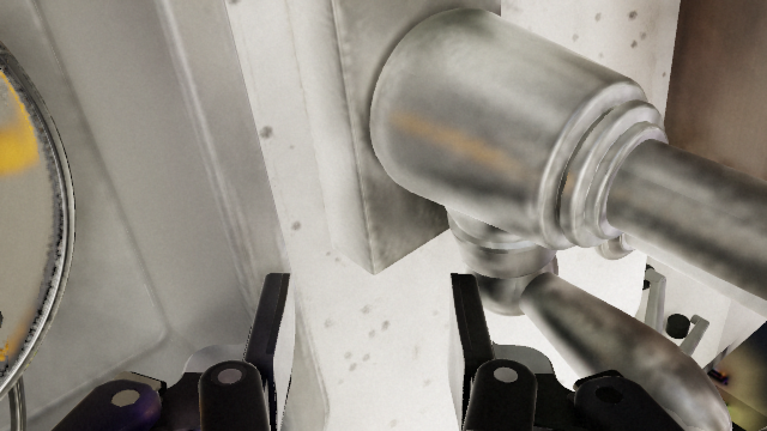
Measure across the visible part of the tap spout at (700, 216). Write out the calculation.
Real size ≈ 1.9 cm
Edge pixels: (680, 259), (725, 165)
Size in pixels = √((725 - 680)² + (259 - 165)²) = 104 px
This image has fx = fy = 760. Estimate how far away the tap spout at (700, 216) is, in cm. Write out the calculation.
Distance = focal length × real size / size in pixels = 760 × 1.9 / 104 = 13.9 cm
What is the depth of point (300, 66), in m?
0.180
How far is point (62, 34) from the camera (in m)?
0.198
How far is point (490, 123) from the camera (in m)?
0.151
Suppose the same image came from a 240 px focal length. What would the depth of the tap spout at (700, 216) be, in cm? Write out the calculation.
Distance = focal length × real size / size in pixels = 240 × 1.9 / 104 = 4.4 cm
